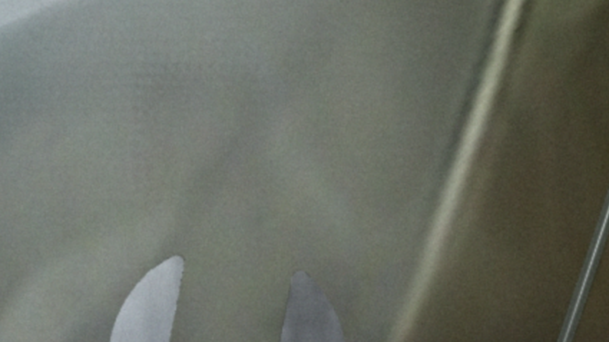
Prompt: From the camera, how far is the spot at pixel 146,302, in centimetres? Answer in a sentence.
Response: The depth is 10.4 cm.

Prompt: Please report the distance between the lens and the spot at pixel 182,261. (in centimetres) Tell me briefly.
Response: Estimated at 10.4 cm.

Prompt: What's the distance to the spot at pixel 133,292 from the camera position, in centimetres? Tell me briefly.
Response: Looks like 10.4 cm.

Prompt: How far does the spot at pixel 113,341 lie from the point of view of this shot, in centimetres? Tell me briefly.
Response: Depth: 10.4 cm.

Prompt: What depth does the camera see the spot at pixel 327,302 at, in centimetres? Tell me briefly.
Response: Maybe 10.5 cm.

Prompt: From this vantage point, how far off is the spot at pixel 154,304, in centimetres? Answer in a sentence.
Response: It's about 10.4 cm away.

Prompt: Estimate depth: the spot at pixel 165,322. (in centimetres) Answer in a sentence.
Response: It's roughly 10.4 cm from the lens.

